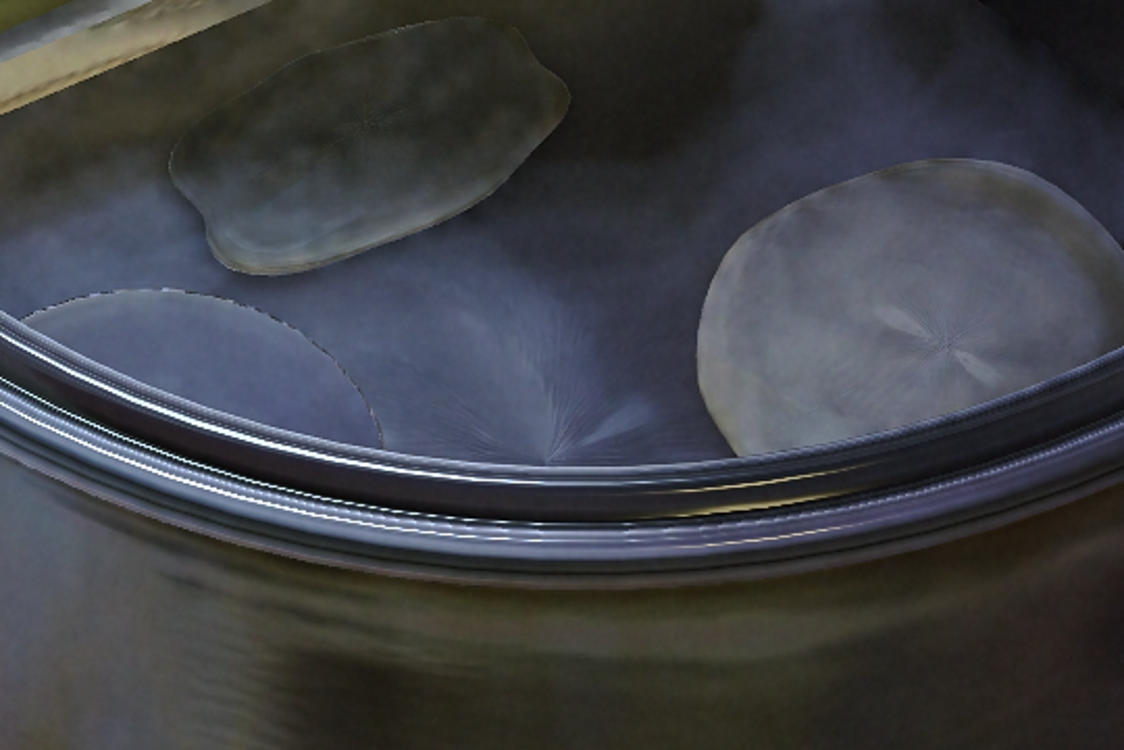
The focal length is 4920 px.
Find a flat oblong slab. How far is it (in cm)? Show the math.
Location: (352, 138)
Opposite edges: (194, 205), (551, 73)
Apparent size = sqrt((551 - 194)^2 + (205 - 73)^2) = 381 px
Physical size ≈ 12.5 cm
Depth = focal length * physical size / apparent size = 4920 * 12.5 / 381 = 161.4 cm
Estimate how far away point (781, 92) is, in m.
1.59
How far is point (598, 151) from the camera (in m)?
1.58
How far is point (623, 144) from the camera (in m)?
1.58
